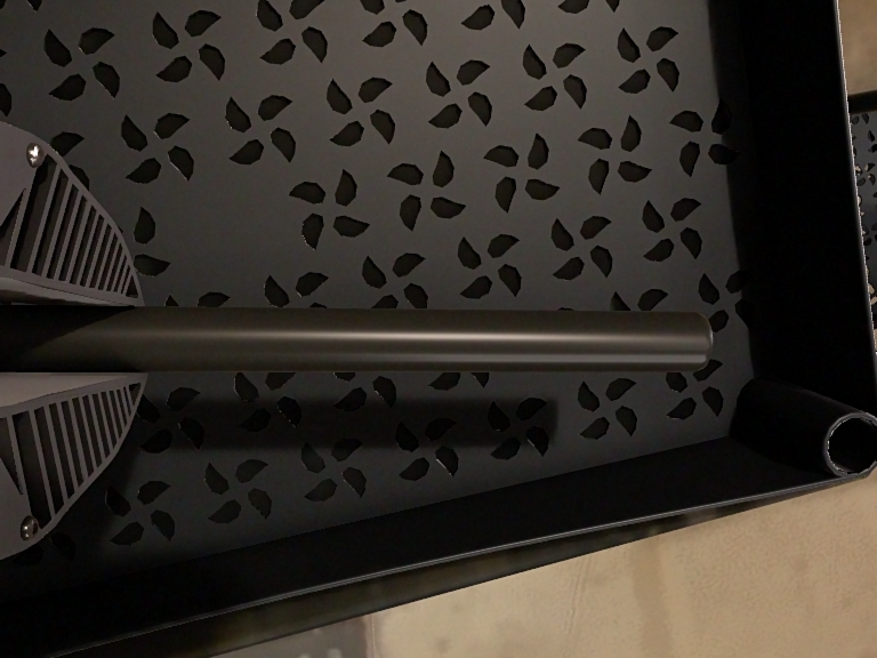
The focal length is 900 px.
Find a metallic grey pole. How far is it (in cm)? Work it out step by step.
Pixel: (302, 335)
Edge pixels: (356, 308), (356, 372)
Size in the image = 372 - 308 = 64 px
Physical size ~ 1.3 cm
Distance = focal length * physical size / size in the image = 900 * 1.3 / 64 = 18.3 cm
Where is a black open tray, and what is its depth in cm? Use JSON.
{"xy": [798, 200], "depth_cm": 25.2}
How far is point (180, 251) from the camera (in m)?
0.251
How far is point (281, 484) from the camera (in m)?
0.265
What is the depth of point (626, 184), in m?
0.266
